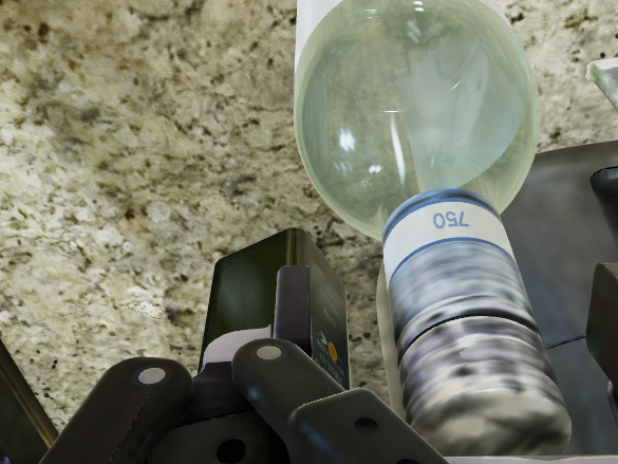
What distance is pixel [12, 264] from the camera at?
Pixel [12, 264] sits about 50.5 cm away.

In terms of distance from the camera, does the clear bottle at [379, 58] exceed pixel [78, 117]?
Nope.

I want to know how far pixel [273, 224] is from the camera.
Depth: 48.3 cm.

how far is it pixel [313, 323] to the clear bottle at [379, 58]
Best guess: 25.3 cm.

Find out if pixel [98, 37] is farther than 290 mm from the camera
Yep.

